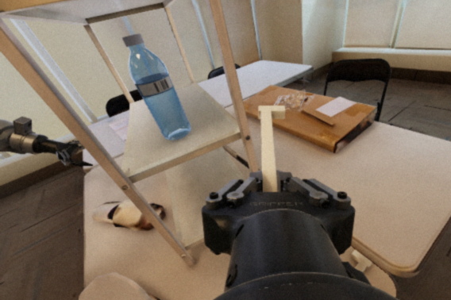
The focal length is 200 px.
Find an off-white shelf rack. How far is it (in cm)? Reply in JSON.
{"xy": [194, 152], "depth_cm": 38.2}
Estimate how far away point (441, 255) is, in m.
1.117
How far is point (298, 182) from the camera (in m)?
0.144
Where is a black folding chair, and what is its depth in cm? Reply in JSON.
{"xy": [342, 68], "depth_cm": 154.4}
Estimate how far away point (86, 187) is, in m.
0.930
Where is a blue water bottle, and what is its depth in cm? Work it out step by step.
Location: (152, 75)
Edges: (142, 98), (172, 83)
Size in pixels = sqrt((172 - 142)^2 + (98 - 83)^2) = 34 px
Physical size ≈ 6.2 cm
Distance = focal length * physical size / size in pixels = 200 * 6.2 / 34 = 36.5 cm
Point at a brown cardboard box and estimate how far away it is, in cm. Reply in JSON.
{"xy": [315, 128], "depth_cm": 86.5}
